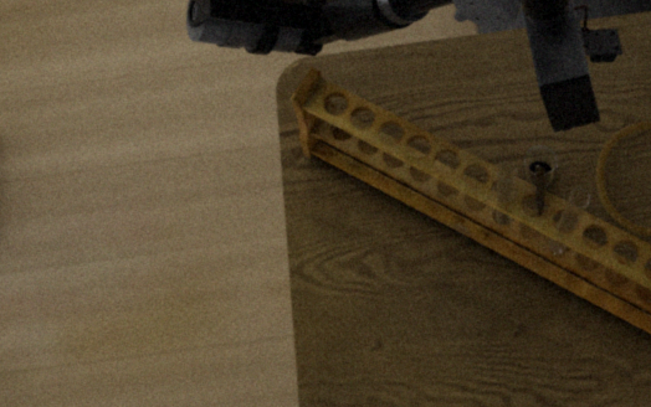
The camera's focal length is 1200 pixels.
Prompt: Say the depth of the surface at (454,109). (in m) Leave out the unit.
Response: 1.47

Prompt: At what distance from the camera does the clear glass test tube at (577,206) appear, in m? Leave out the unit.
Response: 1.20

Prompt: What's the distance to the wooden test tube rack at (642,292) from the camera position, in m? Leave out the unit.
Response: 1.34

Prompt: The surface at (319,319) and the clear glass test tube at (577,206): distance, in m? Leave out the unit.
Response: 0.36

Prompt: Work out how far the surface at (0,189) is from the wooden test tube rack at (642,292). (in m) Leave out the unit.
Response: 1.43

